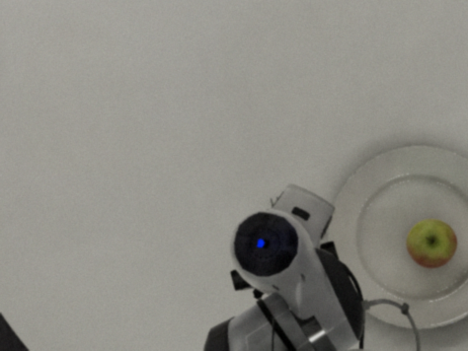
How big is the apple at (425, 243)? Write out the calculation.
Physical size: about 6.9 cm
Endpoints: (406, 243), (457, 243)
Size in the image = 457 - 406 = 51 px
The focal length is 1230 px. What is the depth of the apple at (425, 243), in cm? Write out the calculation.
Distance = focal length * physical size / size in the image = 1230 * 6.9 / 51 = 166.4 cm
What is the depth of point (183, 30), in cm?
181.2
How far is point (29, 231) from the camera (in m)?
1.781
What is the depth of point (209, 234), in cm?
175.9
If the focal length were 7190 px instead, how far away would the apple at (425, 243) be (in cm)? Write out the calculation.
Distance = focal length * physical size / size in the image = 7190 * 6.9 / 51 = 972.8 cm
